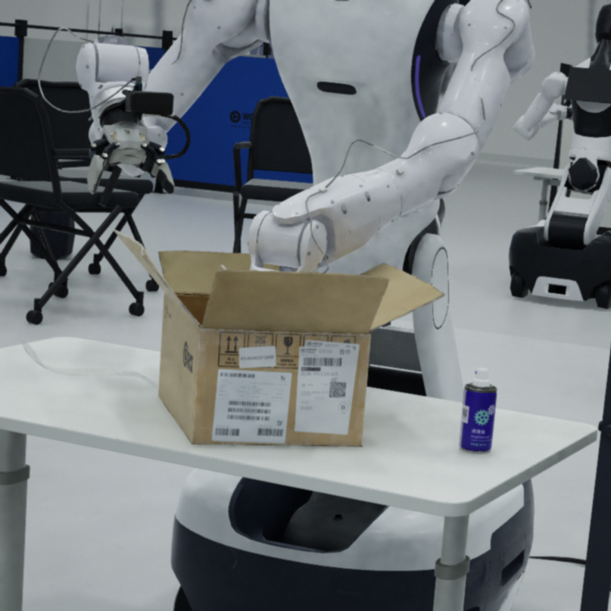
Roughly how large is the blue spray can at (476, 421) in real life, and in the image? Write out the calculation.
Actual size ≈ 9.4 cm
Edges: (474, 453), (480, 386)
Size in the image = √((480 − 474)² + (453 − 386)²) = 67 px
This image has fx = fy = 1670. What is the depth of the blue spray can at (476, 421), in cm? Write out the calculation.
Distance from the camera = focal length × actual size ÷ size in the image = 1670 × 9.4 ÷ 67 = 234.3 cm
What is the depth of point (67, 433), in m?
2.262
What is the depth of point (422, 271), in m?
3.034
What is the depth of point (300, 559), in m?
2.915
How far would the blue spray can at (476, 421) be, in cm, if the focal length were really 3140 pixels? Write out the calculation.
Distance from the camera = focal length × actual size ÷ size in the image = 3140 × 9.4 ÷ 67 = 440.5 cm
